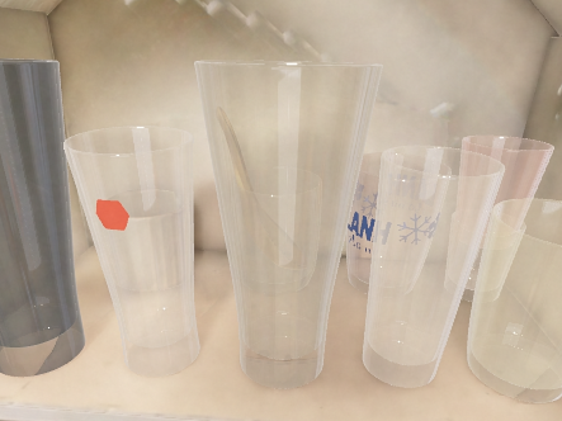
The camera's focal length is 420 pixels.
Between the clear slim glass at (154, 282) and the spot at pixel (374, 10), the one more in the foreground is the clear slim glass at (154, 282).
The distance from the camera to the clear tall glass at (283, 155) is 18.1 cm.
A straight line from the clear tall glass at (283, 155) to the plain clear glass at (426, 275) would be 9.5 cm long.
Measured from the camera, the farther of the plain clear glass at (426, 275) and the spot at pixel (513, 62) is the spot at pixel (513, 62).
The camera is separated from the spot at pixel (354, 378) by 24.9 cm.
